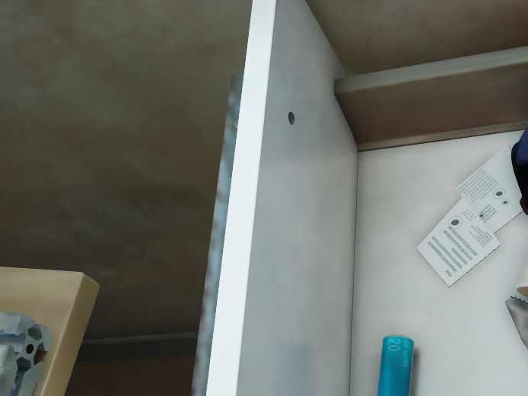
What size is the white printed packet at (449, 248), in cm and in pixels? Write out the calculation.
Actual span ≈ 5.4 cm
Edge pixels: (429, 265), (482, 221)
Span in pixels = sqrt((482 - 429)^2 + (265 - 221)^2) = 69 px
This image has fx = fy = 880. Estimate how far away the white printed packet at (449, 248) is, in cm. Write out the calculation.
Distance = focal length * actual span / span in pixels = 880 * 5.4 / 69 = 68.9 cm
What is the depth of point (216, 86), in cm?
79.9
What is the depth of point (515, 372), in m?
0.626
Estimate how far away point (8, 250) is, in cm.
114.0
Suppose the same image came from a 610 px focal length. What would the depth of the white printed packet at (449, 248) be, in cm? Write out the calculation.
Distance = focal length * actual span / span in pixels = 610 * 5.4 / 69 = 47.7 cm
